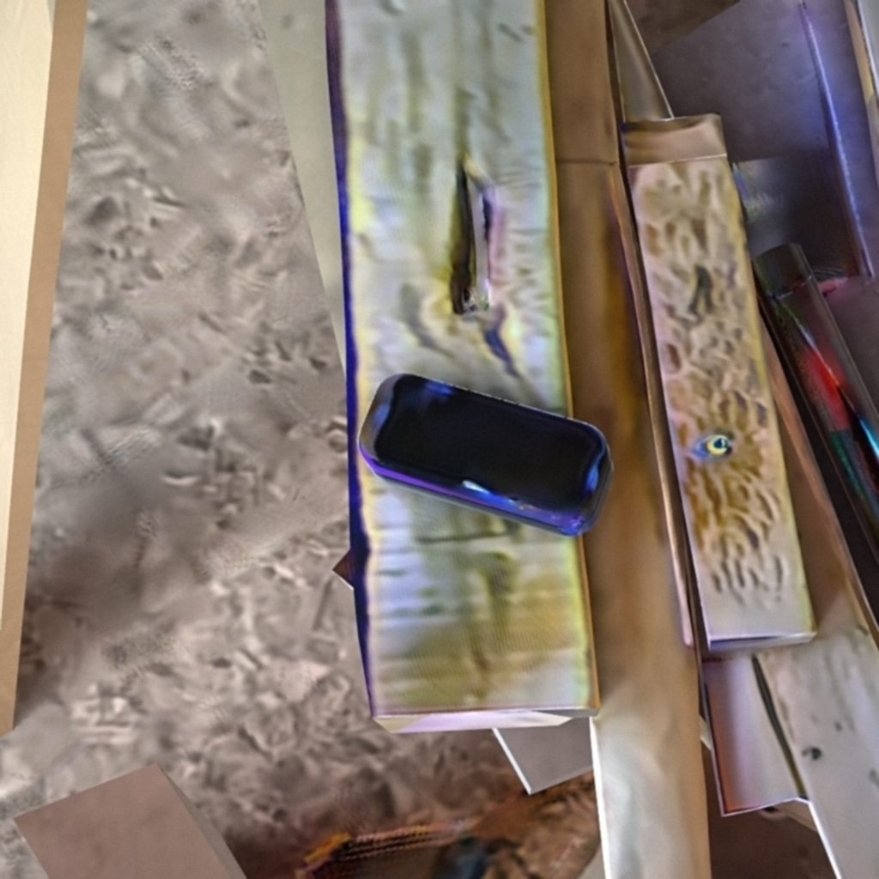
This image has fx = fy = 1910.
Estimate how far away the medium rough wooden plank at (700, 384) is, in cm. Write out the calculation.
Physical span ≈ 5.8 cm
Edge pixels: (663, 391), (769, 372)
Apparent span = √((769 − 663)² + (391 − 372)²) = 108 px
Distance = focal length × physical span ÷ apparent span = 1910 × 5.8 ÷ 108 = 102.6 cm
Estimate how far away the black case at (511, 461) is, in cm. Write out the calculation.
Physical span ≈ 12.5 cm
Edge pixels: (364, 418), (608, 489)
Apparent span = √((608 − 364)² + (489 − 418)²) = 254 px
Distance = focal length × physical span ÷ apparent span = 1910 × 12.5 ÷ 254 = 94.0 cm
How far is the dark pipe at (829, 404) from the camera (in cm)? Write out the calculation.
Physical span ≈ 3.3 cm
Edge pixels: (810, 413), (865, 388)
Apparent span = √((865 − 810)² + (413 − 388)²) = 60 px
Distance = focal length × physical span ÷ apparent span = 1910 × 3.3 ÷ 60 = 105.0 cm
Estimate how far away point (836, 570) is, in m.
0.998
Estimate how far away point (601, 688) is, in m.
0.950
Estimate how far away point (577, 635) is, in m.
0.930
